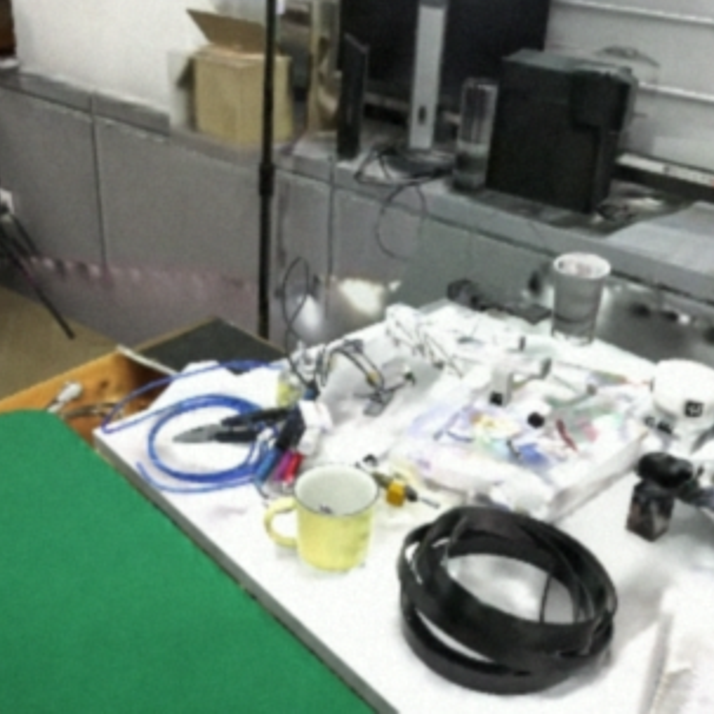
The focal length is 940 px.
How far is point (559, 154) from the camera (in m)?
1.941
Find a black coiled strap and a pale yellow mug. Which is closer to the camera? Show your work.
Black coiled strap: at (507, 686), depth ≈ 89.9 cm
Pale yellow mug: at (359, 496), depth ≈ 108.5 cm
Comparison: 89.9 < 108.5
Closer to the camera: black coiled strap
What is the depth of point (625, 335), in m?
1.858
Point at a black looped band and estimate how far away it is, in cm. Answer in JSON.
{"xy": [496, 653], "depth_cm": 88.9}
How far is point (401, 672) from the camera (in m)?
0.924
